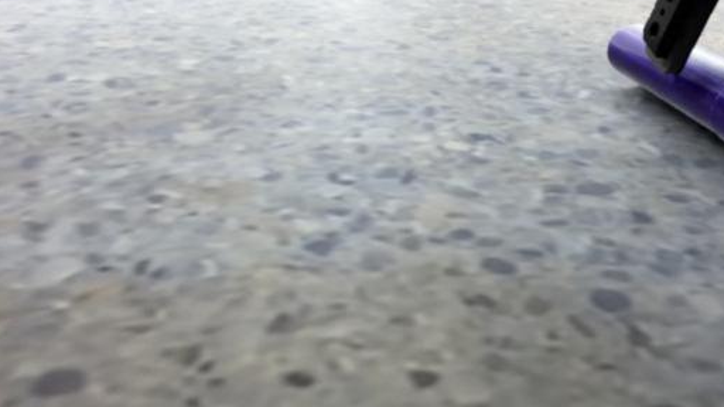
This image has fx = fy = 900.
Input: Ranking the spot at <195, 225> and the spot at <269, 110> by distance from the camera, which comes out farther? Return JSON.
Output: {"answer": "spot at <269, 110>"}
Input: Ranking the spot at <611, 119> and the spot at <461, 366> by distance from the camera, which comes out farther? Return JSON.
Output: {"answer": "spot at <611, 119>"}
Input: What is the depth value of the spot at <678, 77> in inches? Return JSON.
Output: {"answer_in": 14.9}
Input: How far into the scene is the spot at <498, 68>, counting from the camera in inches? Return JSON.
Output: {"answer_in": 18.4}
